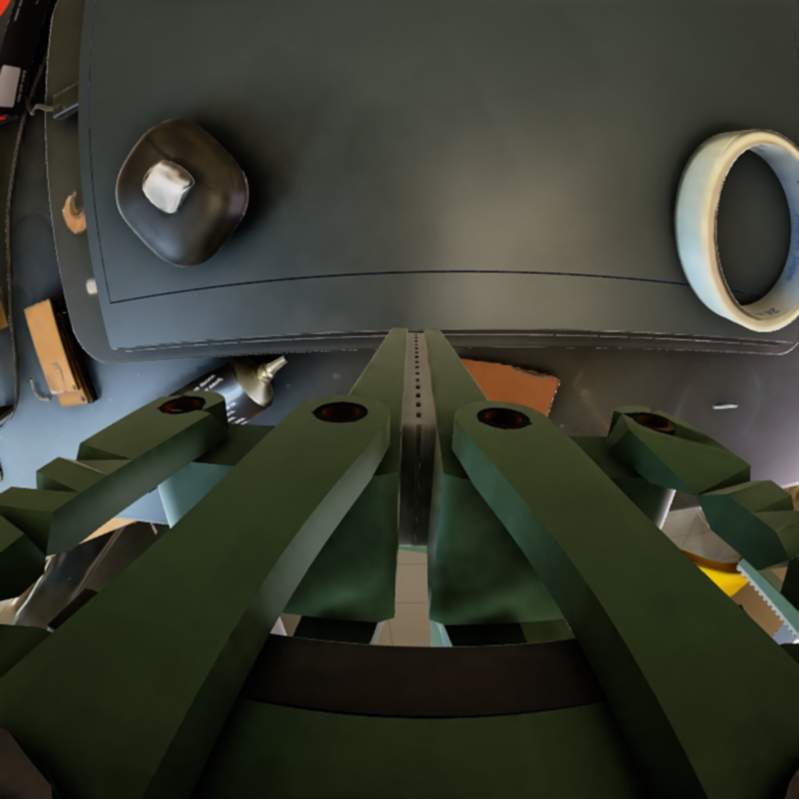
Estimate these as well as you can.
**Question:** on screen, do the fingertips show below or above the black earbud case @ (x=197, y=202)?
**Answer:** Below.

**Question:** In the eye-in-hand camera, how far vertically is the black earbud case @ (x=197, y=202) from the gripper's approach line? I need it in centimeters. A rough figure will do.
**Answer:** 6 cm up.

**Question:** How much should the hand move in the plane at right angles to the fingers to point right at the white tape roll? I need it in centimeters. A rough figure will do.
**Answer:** 11 cm to the right, 7 cm up.

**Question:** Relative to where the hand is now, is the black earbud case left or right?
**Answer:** Left.

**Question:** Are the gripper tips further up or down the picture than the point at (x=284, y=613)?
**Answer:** Up.

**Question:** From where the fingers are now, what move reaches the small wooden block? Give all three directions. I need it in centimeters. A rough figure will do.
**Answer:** 24 cm to the left, 1 cm up, 8 cm forward.

